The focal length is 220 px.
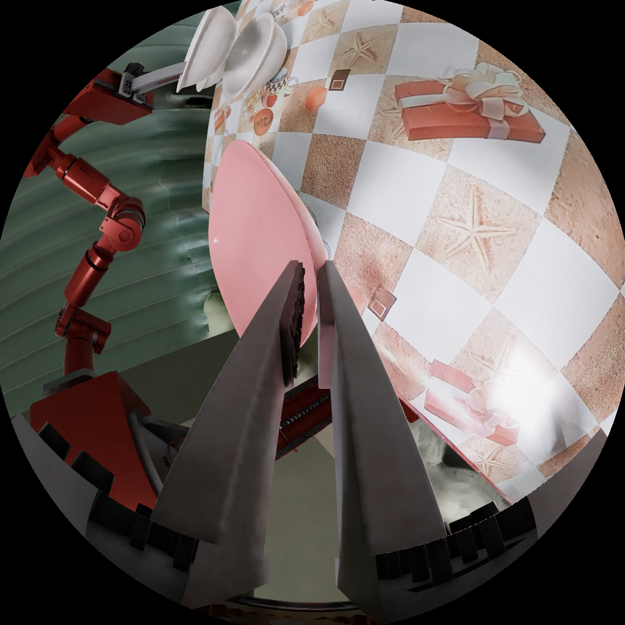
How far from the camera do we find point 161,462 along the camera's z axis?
219 mm

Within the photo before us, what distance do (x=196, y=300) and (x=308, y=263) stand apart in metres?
1.12

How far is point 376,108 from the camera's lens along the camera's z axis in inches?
4.43

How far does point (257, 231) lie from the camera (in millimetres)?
166

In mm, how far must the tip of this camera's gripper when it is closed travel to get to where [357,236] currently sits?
99

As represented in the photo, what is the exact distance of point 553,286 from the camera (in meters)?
0.07

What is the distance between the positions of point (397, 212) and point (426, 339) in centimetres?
9.7

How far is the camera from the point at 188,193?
702mm

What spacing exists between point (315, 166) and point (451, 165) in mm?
128

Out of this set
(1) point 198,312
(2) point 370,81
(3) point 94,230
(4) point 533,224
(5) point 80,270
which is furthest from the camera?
(1) point 198,312

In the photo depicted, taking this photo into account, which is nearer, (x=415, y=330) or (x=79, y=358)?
(x=415, y=330)

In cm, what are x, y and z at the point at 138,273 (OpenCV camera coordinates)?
(-74.3, -16.6, 73.1)

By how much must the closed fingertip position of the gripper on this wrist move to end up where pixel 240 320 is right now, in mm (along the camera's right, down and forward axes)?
(-65, 21, 98)

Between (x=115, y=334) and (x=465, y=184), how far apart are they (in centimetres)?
129.8

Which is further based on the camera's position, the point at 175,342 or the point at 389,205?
the point at 175,342

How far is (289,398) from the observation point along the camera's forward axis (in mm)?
571

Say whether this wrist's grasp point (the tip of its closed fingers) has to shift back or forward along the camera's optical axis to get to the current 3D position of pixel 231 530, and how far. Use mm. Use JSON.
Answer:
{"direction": "back", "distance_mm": 85}

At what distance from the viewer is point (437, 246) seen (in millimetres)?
125

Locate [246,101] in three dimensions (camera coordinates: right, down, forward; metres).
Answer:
(-0.103, -0.328, 0.221)

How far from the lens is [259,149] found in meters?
0.23

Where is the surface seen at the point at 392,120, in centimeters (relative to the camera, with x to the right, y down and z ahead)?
(5.8, -13.8, 10.9)

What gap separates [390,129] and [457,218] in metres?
0.08

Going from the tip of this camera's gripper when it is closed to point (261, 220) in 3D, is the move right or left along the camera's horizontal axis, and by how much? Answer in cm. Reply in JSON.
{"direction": "left", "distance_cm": 3.9}

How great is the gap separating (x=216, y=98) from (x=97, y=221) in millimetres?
614

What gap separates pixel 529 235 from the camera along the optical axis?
7.5 centimetres

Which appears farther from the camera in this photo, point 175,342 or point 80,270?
point 175,342

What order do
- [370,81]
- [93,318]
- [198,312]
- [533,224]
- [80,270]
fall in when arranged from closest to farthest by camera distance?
1. [533,224]
2. [370,81]
3. [80,270]
4. [93,318]
5. [198,312]
